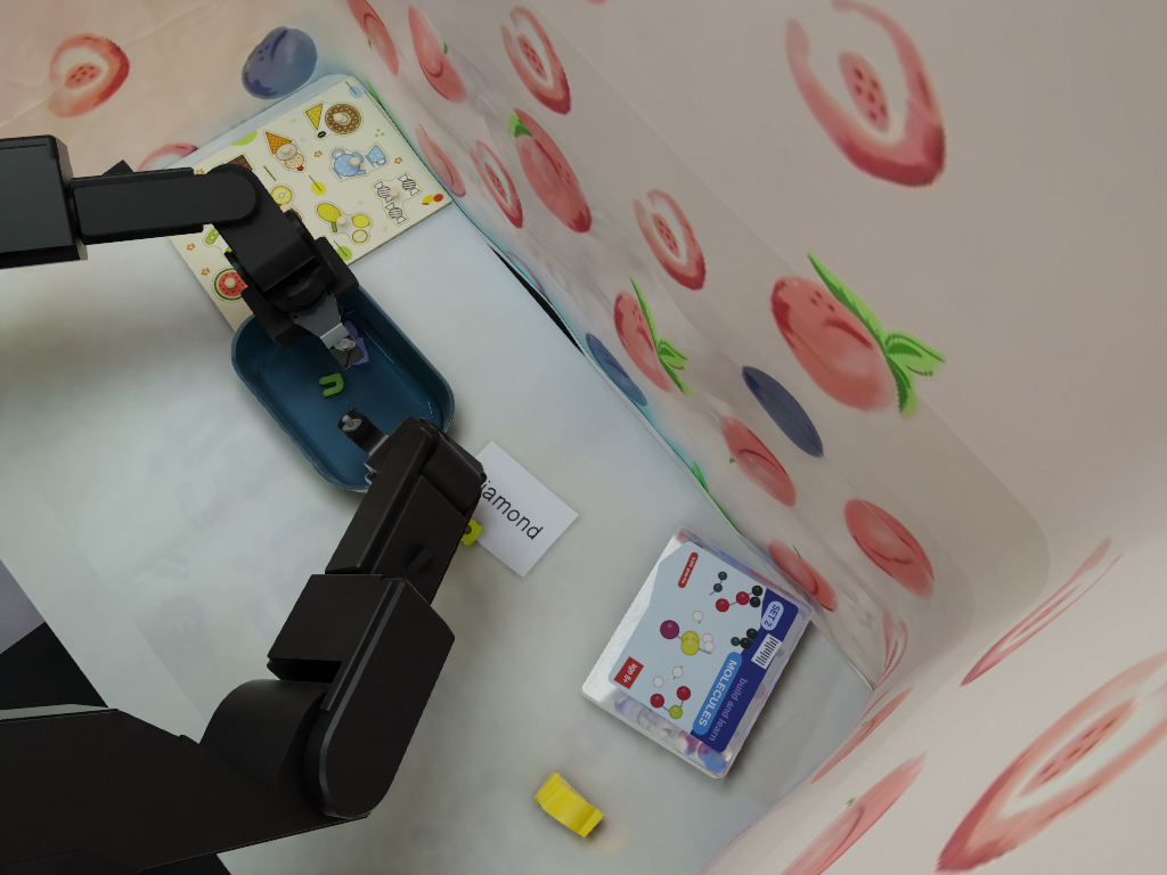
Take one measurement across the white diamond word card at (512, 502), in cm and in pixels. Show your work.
True span ≈ 9.0 cm
Edge pixels: (479, 542), (534, 477)
Span in pixels = √((534 - 479)² + (542 - 477)²) = 85 px
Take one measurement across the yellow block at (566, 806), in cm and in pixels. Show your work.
True span ≈ 6.4 cm
Edge pixels: (542, 784), (591, 829)
Span in pixels = √((591 - 542)² + (829 - 784)²) = 67 px
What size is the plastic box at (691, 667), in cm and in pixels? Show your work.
True span ≈ 19.5 cm
Edge pixels: (649, 738), (751, 568)
Span in pixels = √((751 - 649)² + (738 - 568)²) = 198 px
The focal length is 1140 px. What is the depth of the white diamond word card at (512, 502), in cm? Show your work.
Distance from the camera = focal length × true span / span in pixels = 1140 × 9.0 / 85 = 120.7 cm
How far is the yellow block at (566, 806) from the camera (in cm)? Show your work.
Distance from the camera = focal length × true span / span in pixels = 1140 × 6.4 / 67 = 108.9 cm
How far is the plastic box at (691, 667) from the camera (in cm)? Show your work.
Distance from the camera = focal length × true span / span in pixels = 1140 × 19.5 / 198 = 112.3 cm
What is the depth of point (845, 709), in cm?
113.1
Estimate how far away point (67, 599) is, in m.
1.167
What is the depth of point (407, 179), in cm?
134.6
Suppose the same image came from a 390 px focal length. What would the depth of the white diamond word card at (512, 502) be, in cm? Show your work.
Distance from the camera = focal length × true span / span in pixels = 390 × 9.0 / 85 = 41.3 cm
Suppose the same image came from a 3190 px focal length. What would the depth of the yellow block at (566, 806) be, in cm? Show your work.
Distance from the camera = focal length × true span / span in pixels = 3190 × 6.4 / 67 = 304.7 cm
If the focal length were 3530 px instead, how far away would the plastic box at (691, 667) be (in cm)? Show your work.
Distance from the camera = focal length × true span / span in pixels = 3530 × 19.5 / 198 = 347.7 cm
